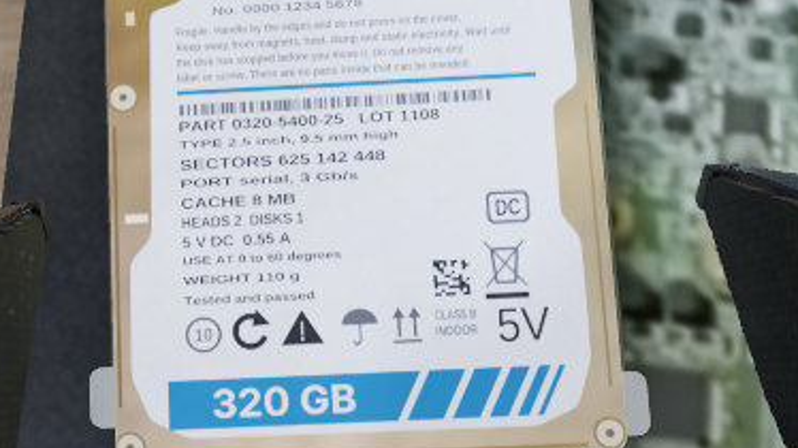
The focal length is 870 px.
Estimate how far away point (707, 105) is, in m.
0.157
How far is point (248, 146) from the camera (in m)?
0.124
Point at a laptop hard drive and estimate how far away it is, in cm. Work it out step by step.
Pixel: (365, 325)
Opposite edges: (106, 154), (603, 134)
Size in the image = √((603 - 106)² + (154 - 134)²) = 497 px
True size ≈ 7.1 cm
Depth = focal length · true size / size in the image = 870 · 7.1 / 497 = 12.4 cm
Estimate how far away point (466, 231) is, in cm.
12.2
